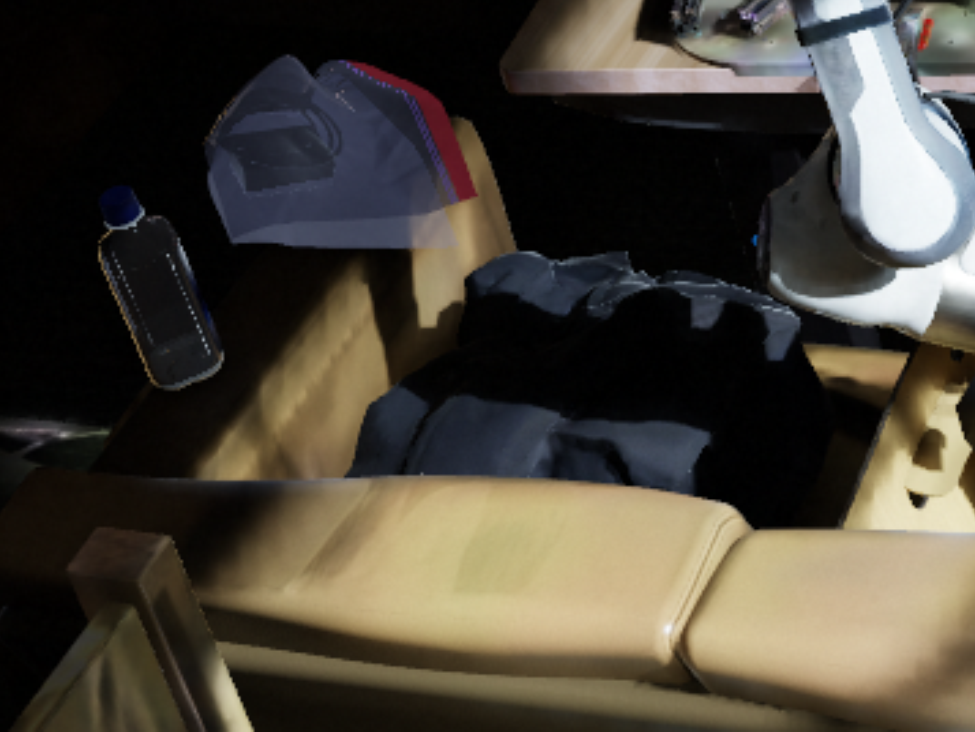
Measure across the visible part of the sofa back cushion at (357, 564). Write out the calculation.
True span ≈ 13.4 cm
Edges: (353, 660), (362, 478)
Span in pixels = √((362 - 353)² + (660 - 478)²) = 182 px
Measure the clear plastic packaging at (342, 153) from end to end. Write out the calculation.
True span ≈ 22.3 cm
Edges: (205, 145), (466, 162)
Span in pixels = √((466 - 205)² + (162 - 145)²) = 262 px
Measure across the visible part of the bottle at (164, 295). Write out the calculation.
True span ≈ 6.3 cm
Edges: (123, 313), (196, 283)
Span in pixels = √((196 - 123)² + (313 - 283)²) = 79 px
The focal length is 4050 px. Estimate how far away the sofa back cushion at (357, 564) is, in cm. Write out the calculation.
Distance from the camera = focal length × true span / span in pixels = 4050 × 13.4 / 182 = 298.2 cm
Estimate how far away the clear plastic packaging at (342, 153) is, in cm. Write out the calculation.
Distance from the camera = focal length × true span / span in pixels = 4050 × 22.3 / 262 = 344.7 cm
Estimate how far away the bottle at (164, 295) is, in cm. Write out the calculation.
Distance from the camera = focal length × true span / span in pixels = 4050 × 6.3 / 79 = 323.0 cm
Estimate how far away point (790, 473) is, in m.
3.240
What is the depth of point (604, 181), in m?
4.639
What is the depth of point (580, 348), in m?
3.285
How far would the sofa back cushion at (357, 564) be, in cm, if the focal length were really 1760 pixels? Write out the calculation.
Distance from the camera = focal length × true span / span in pixels = 1760 × 13.4 / 182 = 129.6 cm
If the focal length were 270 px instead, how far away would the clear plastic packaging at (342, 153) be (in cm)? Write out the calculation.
Distance from the camera = focal length × true span / span in pixels = 270 × 22.3 / 262 = 23.0 cm
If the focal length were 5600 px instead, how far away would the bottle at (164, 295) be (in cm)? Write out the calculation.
Distance from the camera = focal length × true span / span in pixels = 5600 × 6.3 / 79 = 446.6 cm
